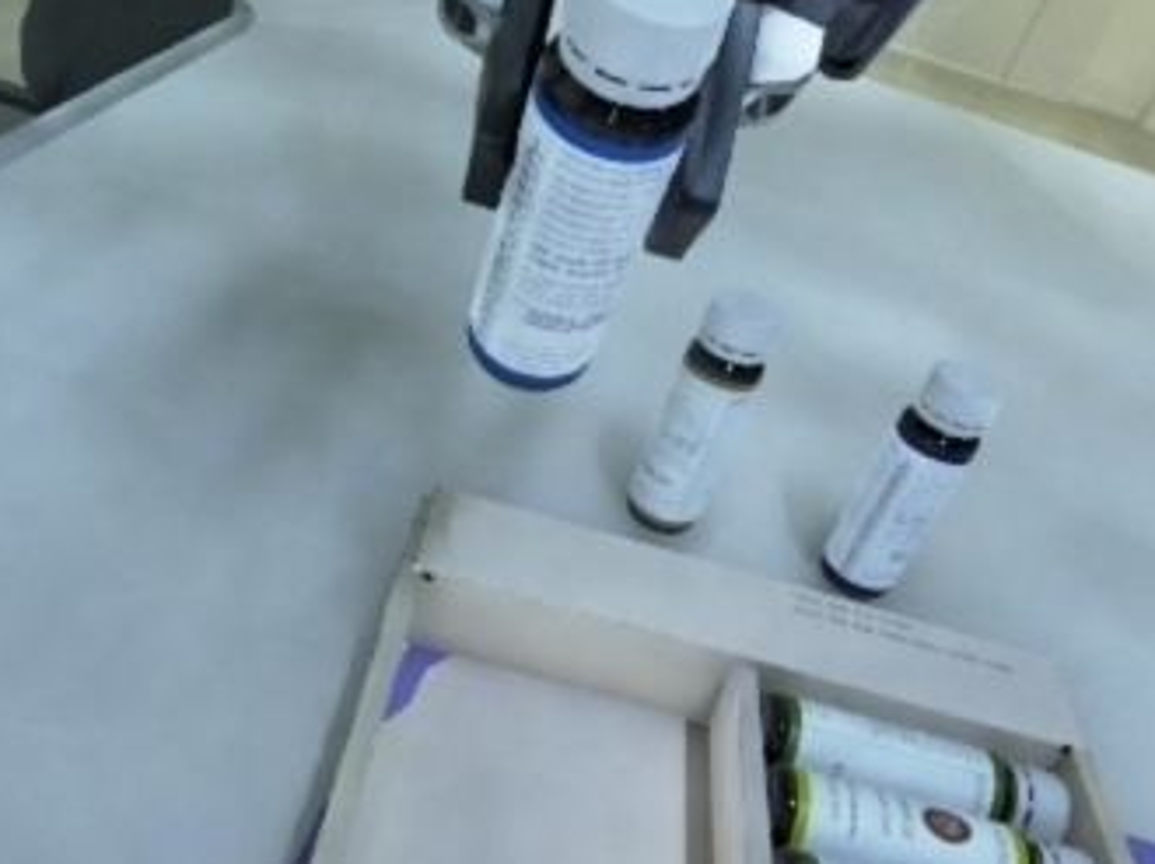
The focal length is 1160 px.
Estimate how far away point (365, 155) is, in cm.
54.6
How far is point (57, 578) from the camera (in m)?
0.29
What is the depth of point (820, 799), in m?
0.26
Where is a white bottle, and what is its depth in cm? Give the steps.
Pixel: (540, 323)
Opposite edges: (501, 197), (639, 249)
Size in pixels = √((639 - 501)² + (249 - 197)²) = 147 px
Physical size ≈ 2.3 cm
Depth = focal length × physical size / size in pixels = 1160 × 2.3 / 147 = 18.1 cm
